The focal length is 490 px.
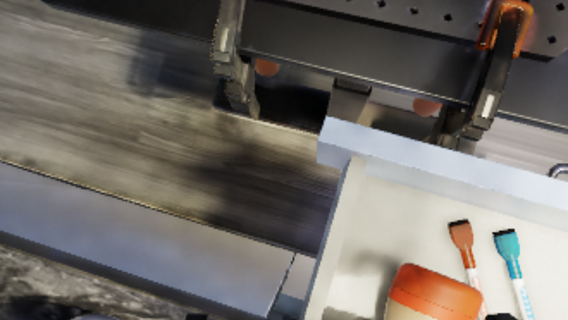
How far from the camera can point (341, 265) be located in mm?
477

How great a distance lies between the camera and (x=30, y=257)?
30.8cm

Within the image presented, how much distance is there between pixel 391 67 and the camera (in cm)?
40.5

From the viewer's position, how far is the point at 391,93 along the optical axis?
46.52 inches

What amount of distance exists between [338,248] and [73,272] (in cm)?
18.9

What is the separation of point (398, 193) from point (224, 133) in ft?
2.50

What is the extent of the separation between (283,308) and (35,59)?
1.07 metres

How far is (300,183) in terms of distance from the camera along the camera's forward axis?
116.7 cm

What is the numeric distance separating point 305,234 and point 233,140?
28.9 centimetres

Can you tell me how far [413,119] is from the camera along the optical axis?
1.07 meters

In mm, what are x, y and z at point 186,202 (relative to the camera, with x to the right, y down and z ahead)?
(-241, 106, 1176)

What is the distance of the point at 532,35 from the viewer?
1.272 ft

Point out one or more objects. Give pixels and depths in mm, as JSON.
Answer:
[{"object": "blue marker", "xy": [520, 296], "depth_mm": 454}]

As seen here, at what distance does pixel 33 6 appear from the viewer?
126.3cm

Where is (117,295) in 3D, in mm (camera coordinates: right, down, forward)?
(-107, 88, 301)
